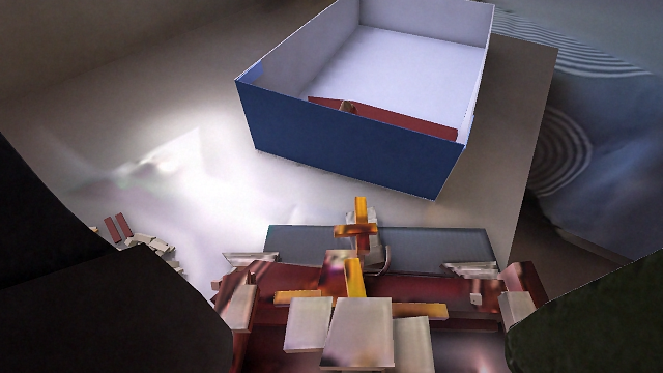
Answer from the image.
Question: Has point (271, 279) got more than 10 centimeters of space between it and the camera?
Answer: yes

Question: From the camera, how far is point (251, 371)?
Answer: 16.2 centimeters

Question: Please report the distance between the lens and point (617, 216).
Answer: 59.9 centimeters

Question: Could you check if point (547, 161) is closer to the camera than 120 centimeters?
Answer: yes

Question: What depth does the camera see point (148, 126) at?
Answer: 32.3 centimeters

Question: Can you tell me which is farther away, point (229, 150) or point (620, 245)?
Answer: point (620, 245)

